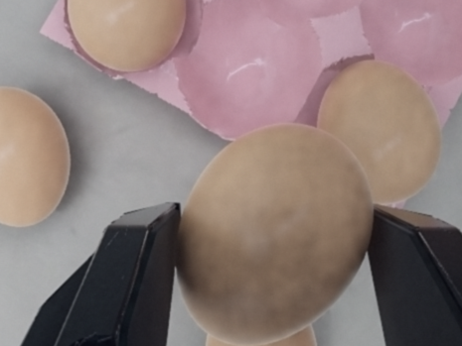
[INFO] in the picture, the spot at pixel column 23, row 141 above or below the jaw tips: above
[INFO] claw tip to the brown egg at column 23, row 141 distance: 10 cm
